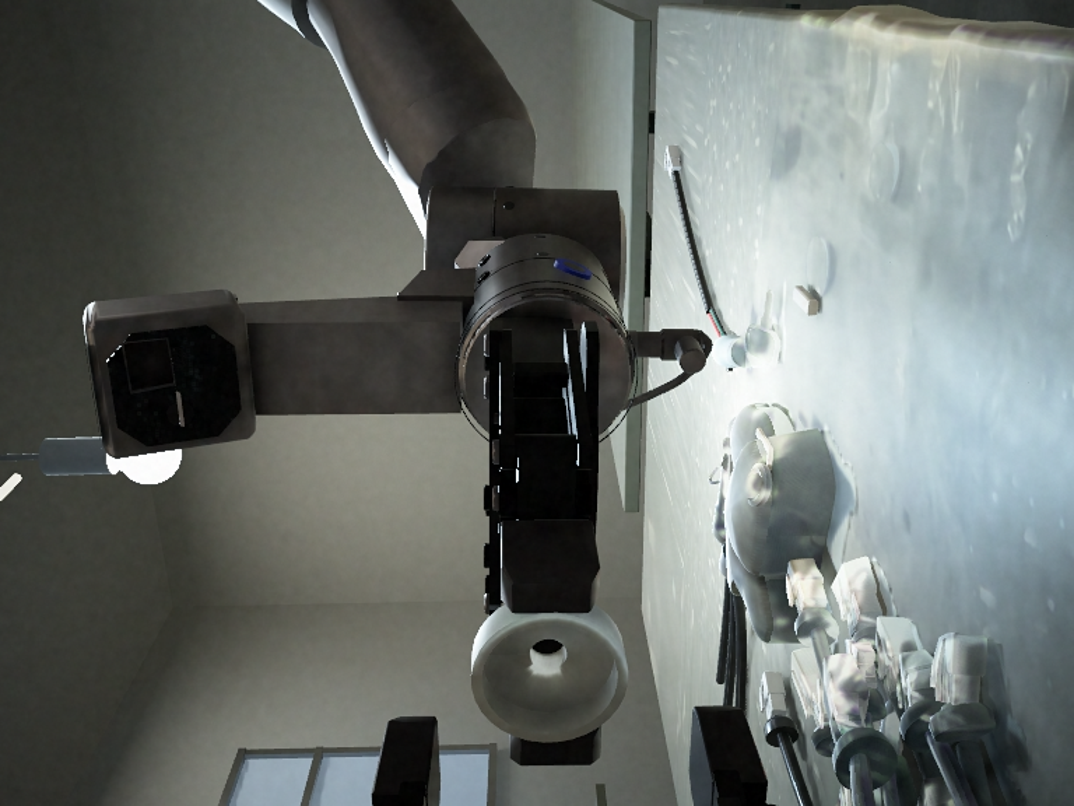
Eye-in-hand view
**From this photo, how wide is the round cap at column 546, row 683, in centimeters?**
about 2.9 centimeters

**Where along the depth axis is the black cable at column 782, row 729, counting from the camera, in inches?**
about 25.6 inches

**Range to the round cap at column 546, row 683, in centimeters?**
about 19.9 centimeters

